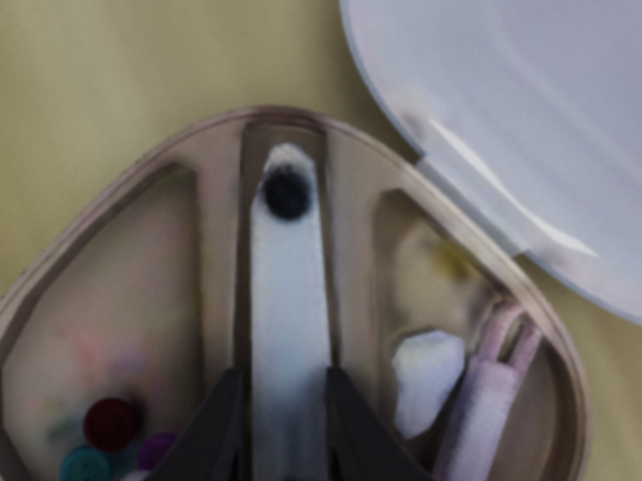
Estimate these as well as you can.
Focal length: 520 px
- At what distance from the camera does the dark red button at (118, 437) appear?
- 11.1 centimeters
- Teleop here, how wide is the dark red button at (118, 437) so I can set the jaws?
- 1.2 centimeters
